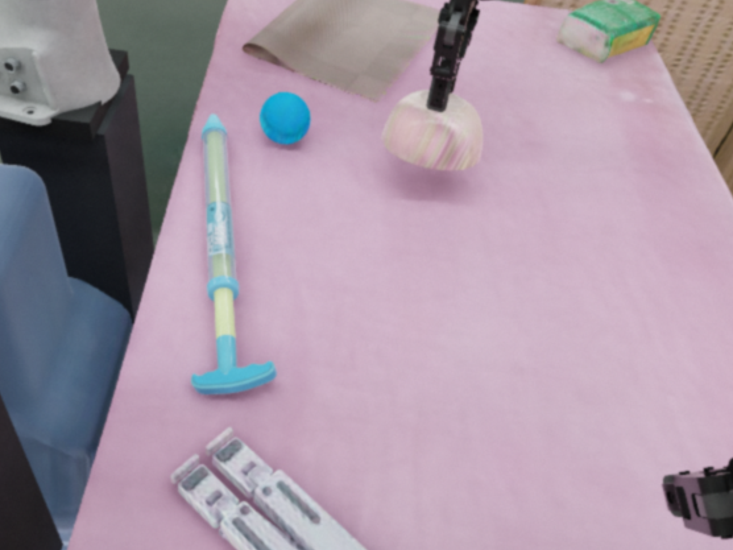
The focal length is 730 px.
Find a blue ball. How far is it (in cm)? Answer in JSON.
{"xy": [277, 123], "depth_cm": 88.5}
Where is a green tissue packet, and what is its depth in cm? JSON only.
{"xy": [589, 37], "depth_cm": 115.2}
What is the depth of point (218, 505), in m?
0.572
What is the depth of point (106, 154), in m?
0.926
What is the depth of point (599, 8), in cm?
117.5
